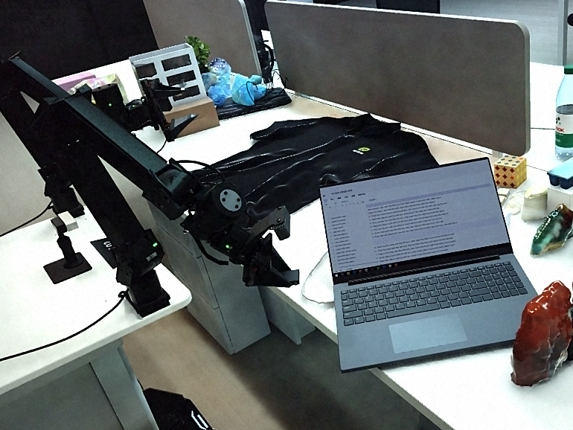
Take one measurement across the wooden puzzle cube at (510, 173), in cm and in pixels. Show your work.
Actual size ≈ 8.0 cm
Opposite edges: (510, 155), (510, 188)
Size in pixels = 188 - 155 = 33 px
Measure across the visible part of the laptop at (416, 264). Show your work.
Actual size ≈ 34.9 cm
Opposite edges: (332, 279), (512, 248)
Size in pixels = √((512 - 332)² + (279 - 248)²) = 183 px
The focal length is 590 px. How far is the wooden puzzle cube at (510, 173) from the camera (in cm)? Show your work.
Distance from the camera = focal length × actual size / size in pixels = 590 × 8.0 / 33 = 143.0 cm
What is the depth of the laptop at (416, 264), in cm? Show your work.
Distance from the camera = focal length × actual size / size in pixels = 590 × 34.9 / 183 = 112.5 cm
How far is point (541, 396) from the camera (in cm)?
83.9
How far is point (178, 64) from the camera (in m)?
2.00
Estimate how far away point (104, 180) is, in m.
1.06
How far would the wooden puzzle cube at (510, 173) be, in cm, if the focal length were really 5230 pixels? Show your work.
Distance from the camera = focal length × actual size / size in pixels = 5230 × 8.0 / 33 = 1267.9 cm
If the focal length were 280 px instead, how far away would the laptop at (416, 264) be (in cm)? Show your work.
Distance from the camera = focal length × actual size / size in pixels = 280 × 34.9 / 183 = 53.4 cm
